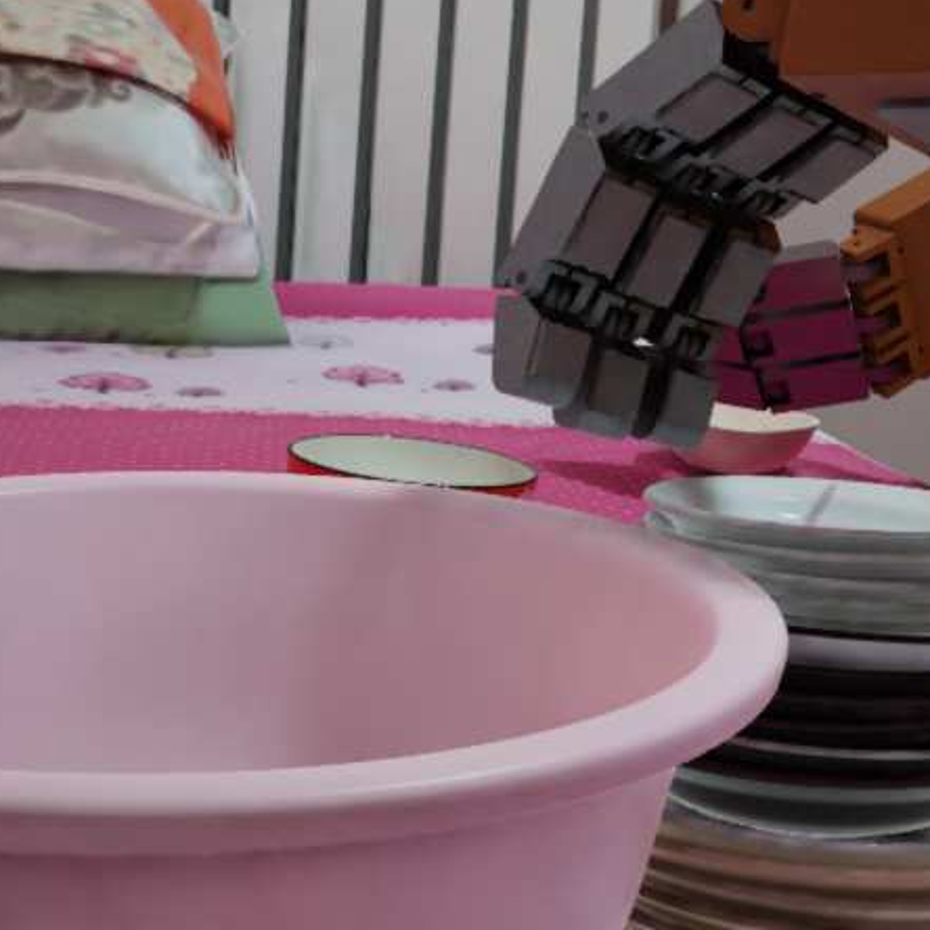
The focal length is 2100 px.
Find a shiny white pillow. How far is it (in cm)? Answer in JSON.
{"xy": [89, 124], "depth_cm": 172.9}
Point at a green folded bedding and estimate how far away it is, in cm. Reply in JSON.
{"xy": [202, 306], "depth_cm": 183.7}
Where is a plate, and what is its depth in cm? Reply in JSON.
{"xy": [845, 803], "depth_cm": 69.2}
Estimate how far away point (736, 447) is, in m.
1.440
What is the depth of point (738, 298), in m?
0.806
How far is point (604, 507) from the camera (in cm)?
134.3
